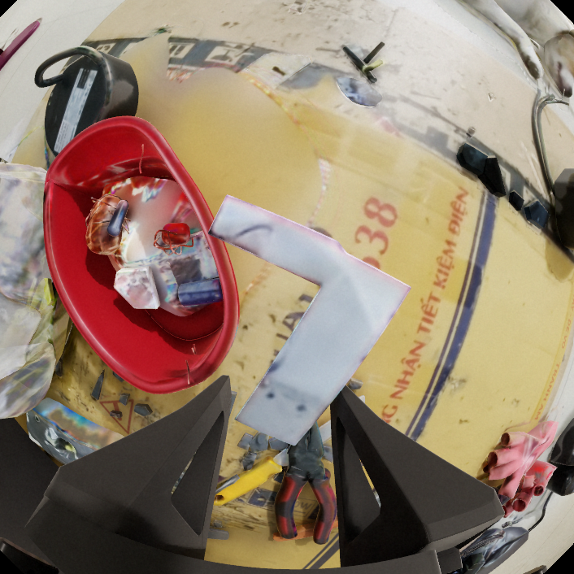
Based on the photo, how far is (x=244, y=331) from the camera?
236 millimetres

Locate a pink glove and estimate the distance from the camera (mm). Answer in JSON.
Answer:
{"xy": [527, 451], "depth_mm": 217}

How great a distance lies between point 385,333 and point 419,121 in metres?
0.235

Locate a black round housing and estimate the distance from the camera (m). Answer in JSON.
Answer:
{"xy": [83, 104], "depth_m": 0.156}

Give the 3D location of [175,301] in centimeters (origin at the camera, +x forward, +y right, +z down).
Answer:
(20.4, -9.0, 1.2)

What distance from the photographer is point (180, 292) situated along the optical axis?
0.193m

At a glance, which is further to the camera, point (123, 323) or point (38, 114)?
point (38, 114)

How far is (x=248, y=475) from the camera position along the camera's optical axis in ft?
0.741

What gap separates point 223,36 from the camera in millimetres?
227

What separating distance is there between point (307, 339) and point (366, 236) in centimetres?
16.7

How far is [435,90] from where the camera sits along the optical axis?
0.779ft

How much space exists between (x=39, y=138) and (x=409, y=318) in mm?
519

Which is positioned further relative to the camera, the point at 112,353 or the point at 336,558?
the point at 336,558

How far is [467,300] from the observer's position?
0.775 ft

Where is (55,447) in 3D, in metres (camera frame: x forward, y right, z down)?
(0.184, -0.262, 0.184)

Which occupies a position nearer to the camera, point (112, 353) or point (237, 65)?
point (112, 353)

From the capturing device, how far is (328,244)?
90 millimetres

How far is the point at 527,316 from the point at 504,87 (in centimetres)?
35.8

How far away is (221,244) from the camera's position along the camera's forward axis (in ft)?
0.474
